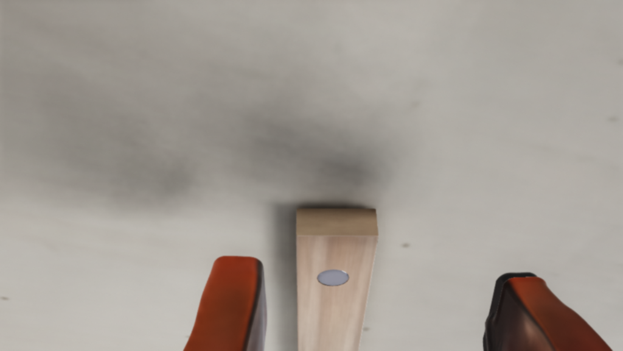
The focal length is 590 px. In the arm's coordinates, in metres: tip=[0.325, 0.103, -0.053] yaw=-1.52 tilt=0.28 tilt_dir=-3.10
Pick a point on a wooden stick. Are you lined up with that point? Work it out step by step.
Wooden stick: pixel (341, 247)
Going straight down, the gripper lands at: (364, 235)
Gap right in the picture ≈ -0.005 m
Gap up in the picture ≈ -0.004 m
Picture right, in the arm's axes = (cos(yaw), sin(yaw)) = (cos(-1.52), sin(-1.52)) = (0.051, -0.999)
Picture up, in the arm's axes = (-sin(yaw), cos(yaw)) = (0.999, 0.051)
Move = gap right × picture right + gap up × picture up = -0.005 × (0.051, -0.999) + (-0.004) × (0.999, 0.051) = (-0.004, 0.005) m
New position = tip + move = (0.325, 0.103) + (-0.004, 0.005) = (0.321, 0.108) m
Length of the move = √((-0.004)² + 0.005²) = 0.006 m
Lined up (within 0.02 m)? 0.006 < 0.02, so yes
